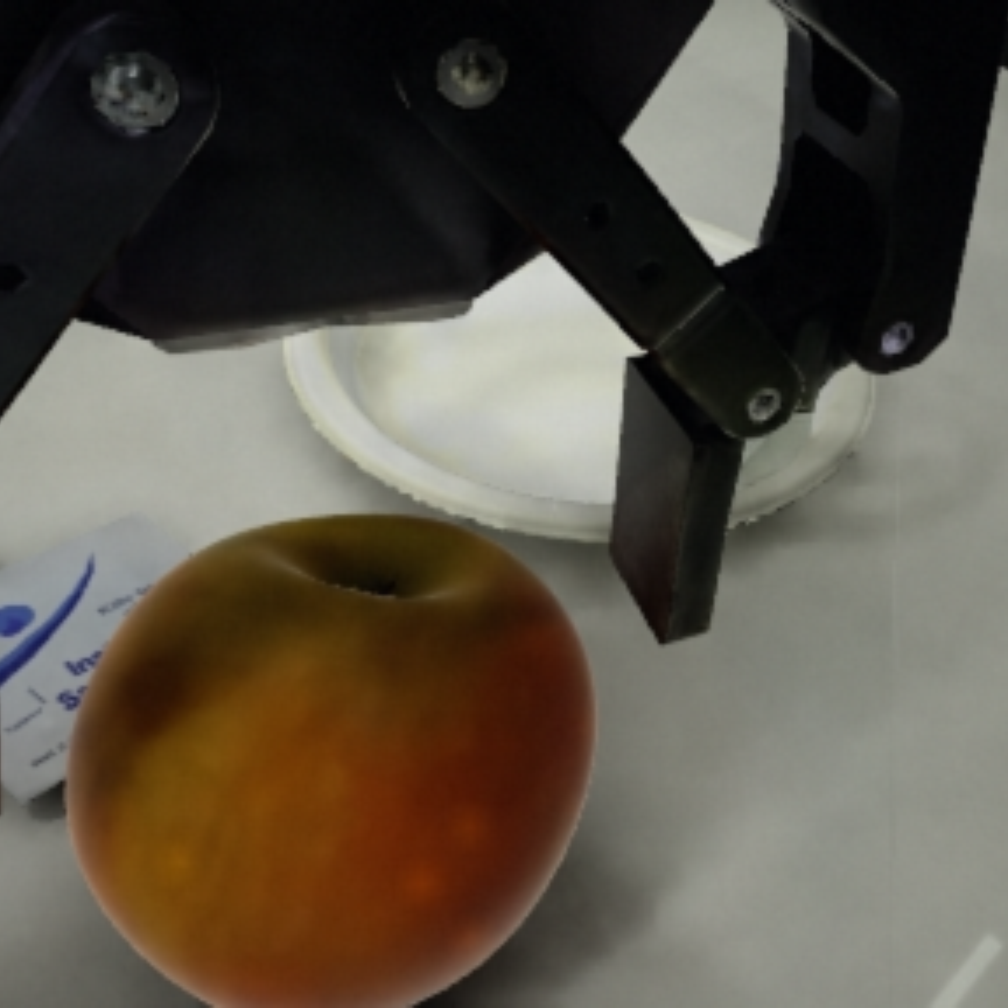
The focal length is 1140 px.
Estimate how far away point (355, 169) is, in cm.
10.2
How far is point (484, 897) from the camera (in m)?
0.15
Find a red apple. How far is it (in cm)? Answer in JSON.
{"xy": [344, 841], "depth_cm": 14.1}
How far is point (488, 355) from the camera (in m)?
0.31
